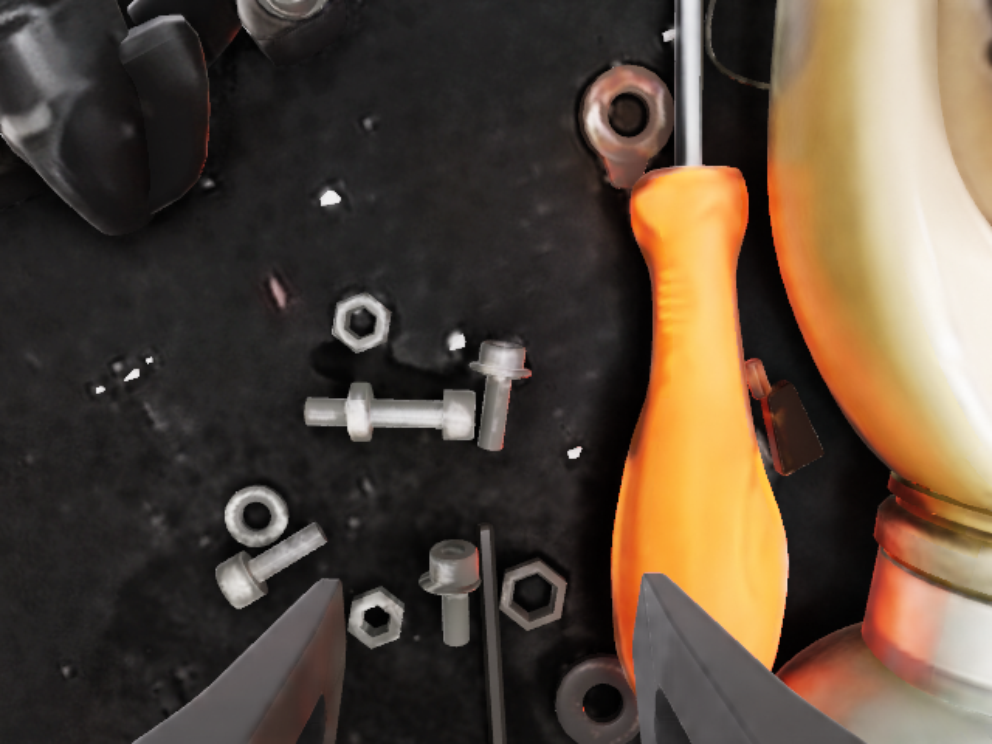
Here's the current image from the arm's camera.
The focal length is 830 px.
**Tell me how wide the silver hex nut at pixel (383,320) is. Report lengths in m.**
About 0.012 meters

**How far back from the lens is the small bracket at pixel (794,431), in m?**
About 0.165 meters

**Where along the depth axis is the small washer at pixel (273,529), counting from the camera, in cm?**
About 16.6 centimeters

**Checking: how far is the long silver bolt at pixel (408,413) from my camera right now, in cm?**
About 16.0 centimeters

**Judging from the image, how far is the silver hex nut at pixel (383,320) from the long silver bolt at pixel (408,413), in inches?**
About 0.7 inches

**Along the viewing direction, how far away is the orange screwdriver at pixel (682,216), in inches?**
About 5.9 inches

